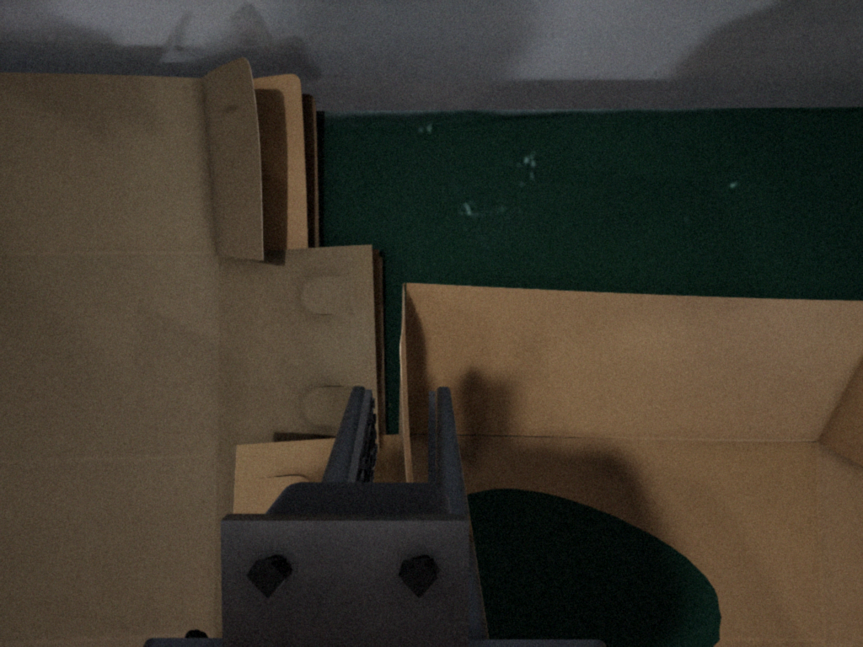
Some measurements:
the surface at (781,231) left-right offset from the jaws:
right 21.6 cm
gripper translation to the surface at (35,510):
left 19.4 cm / down 10.7 cm / forward 6.8 cm
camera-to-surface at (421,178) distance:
31.4 cm
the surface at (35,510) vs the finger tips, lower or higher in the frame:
lower
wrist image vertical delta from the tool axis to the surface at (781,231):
up 1.1 cm
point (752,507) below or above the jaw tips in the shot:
below
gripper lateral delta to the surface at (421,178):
right 0.4 cm
